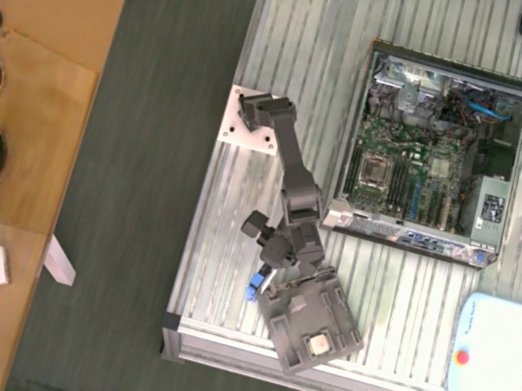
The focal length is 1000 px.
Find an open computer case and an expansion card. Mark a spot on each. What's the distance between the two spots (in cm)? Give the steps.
Open computer case: pixel (382, 113), depth: about 259.0 cm
Expansion card: pixel (320, 276), depth: about 240.1 cm
Offset across the image: about 44.4 cm
Depth offset = 259.0 - 240.1 = 18.9 cm
Straight-line distance = sqrt(offset across the image^2 + depth offset^2) = sqrt(44.4^2 + 18.9^2) = 48.3 cm
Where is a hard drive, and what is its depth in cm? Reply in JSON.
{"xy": [264, 273], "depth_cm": 217.3}
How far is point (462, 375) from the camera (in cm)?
240.4
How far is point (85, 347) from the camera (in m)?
3.216
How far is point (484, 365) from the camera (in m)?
2.419
